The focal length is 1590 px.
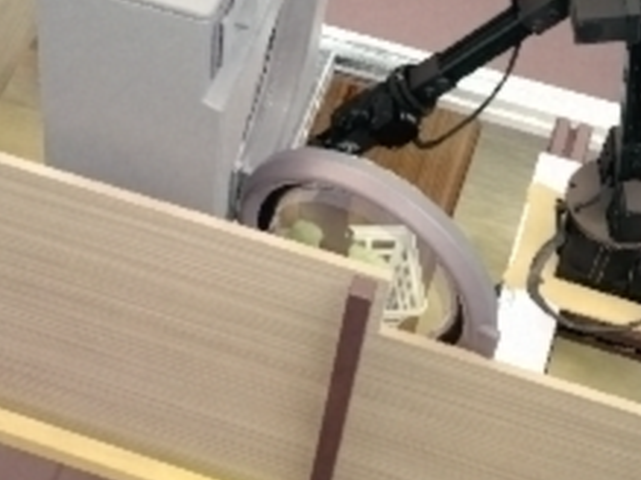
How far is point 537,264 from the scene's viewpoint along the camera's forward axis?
1460 mm

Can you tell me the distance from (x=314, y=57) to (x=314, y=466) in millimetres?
437

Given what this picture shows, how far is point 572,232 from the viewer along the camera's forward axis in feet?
4.833

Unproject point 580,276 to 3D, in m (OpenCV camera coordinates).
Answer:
(0.240, 0.034, 1.493)

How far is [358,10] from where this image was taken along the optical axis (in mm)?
2018

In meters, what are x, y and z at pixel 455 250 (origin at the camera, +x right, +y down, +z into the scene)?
(0.105, 0.008, 1.252)

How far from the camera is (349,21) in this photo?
2.004 metres

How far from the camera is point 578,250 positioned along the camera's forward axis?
147.7 centimetres

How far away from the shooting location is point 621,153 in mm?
1386

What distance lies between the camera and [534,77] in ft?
6.488

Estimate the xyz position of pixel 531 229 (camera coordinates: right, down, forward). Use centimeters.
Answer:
(20.1, -1.0, 153.8)

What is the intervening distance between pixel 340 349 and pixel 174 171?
0.202 metres

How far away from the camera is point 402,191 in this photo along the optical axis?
1247 mm

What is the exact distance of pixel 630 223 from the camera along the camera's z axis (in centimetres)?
140.7
